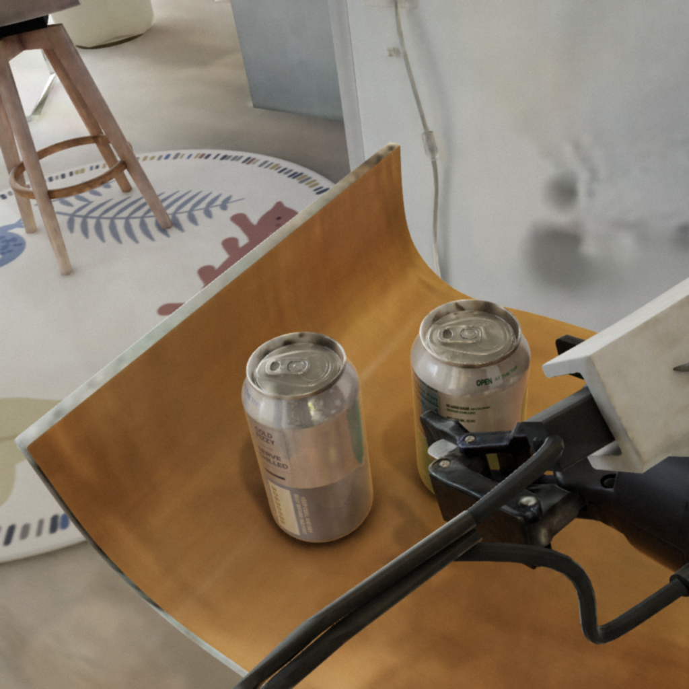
Prompt: distance from camera to the grey can near (312, 426)?
Response: 36 cm

Prompt: Which sits in front relative to the camera, the stool near (66, 64) or the spot at pixel (590, 509)?
Response: The spot at pixel (590, 509)

Prompt: For the spot at pixel (7, 249) and the spot at pixel (95, 487), which is farther from the camera?
Response: The spot at pixel (7, 249)

Prompt: Estimate the camera's range to the spot at pixel (288, 353).
Response: 39 cm

